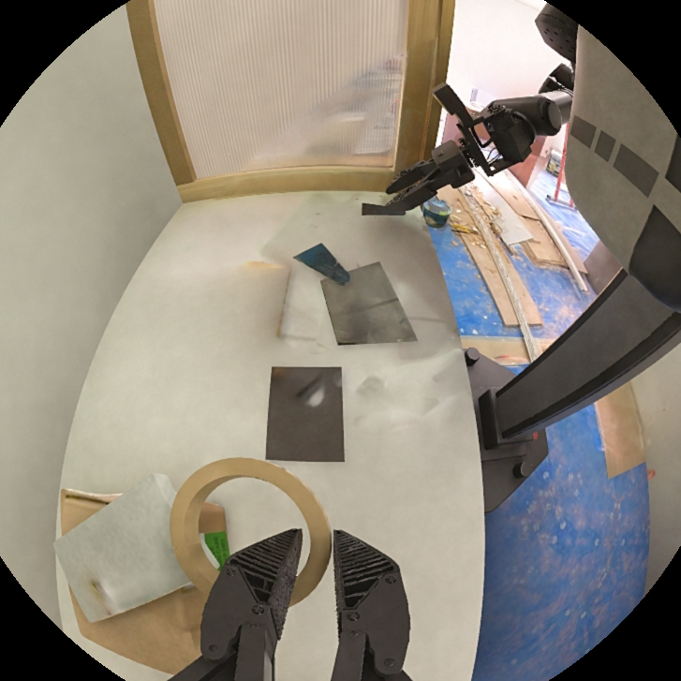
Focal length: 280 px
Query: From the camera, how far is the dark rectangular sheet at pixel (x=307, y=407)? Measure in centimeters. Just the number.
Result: 29.2
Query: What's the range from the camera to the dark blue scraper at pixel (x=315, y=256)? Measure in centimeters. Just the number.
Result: 41.6
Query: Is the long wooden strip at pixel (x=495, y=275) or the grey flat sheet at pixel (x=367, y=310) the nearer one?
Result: grey flat sheet
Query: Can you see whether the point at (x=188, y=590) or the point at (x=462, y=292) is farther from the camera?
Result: point at (x=462, y=292)
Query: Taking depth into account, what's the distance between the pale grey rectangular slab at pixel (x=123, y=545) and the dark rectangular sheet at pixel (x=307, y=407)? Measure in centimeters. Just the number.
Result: 23.5
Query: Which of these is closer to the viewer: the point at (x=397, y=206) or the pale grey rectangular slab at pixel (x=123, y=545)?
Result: pale grey rectangular slab at pixel (x=123, y=545)
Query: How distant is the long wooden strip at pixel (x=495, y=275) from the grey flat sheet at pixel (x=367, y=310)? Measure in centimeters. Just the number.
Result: 152.4
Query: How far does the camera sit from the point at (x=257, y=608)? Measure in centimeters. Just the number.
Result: 6.0
